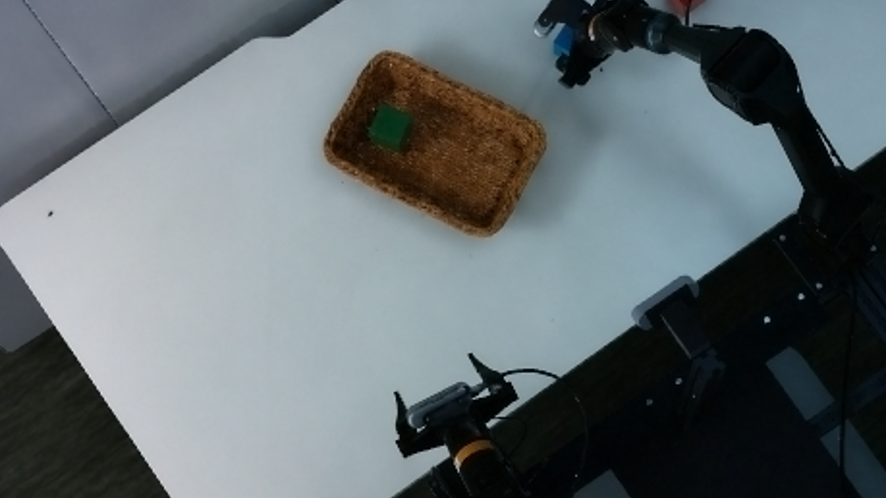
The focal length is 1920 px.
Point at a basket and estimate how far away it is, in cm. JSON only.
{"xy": [531, 139], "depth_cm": 283.0}
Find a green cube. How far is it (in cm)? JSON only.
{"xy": [394, 132], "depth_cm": 282.1}
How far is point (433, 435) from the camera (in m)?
2.45
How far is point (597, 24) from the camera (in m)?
2.70
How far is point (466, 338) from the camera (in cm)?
281.9
